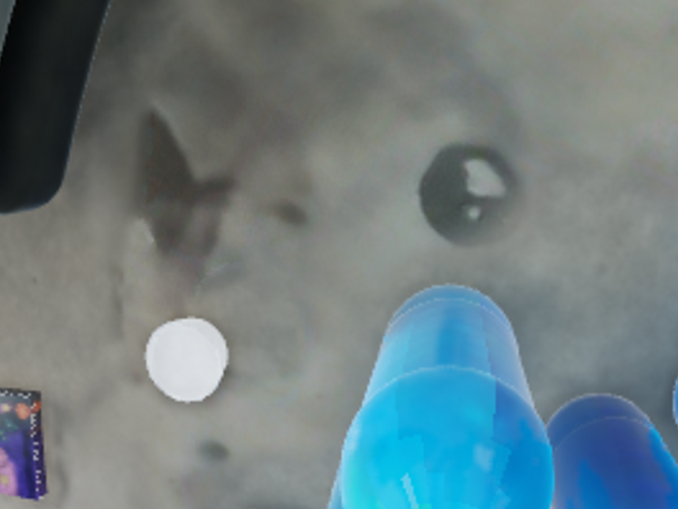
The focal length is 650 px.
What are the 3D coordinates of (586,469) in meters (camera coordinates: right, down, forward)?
(0.119, 0.104, 0.285)

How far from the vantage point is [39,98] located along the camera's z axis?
30.6 centimetres

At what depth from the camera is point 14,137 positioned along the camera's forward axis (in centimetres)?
30.3

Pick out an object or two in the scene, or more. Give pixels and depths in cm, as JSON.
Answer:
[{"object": "unlabelled blue bottle", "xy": [443, 453], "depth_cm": 17.7}]

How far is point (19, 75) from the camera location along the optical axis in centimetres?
29.4

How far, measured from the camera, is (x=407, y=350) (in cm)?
25.7

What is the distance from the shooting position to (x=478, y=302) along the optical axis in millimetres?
331

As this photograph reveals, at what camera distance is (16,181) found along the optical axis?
0.31 meters

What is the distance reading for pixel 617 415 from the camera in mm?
326

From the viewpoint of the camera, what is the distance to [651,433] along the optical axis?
310 mm

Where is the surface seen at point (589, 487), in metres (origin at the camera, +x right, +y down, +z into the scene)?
(0.115, 0.108, 0.270)
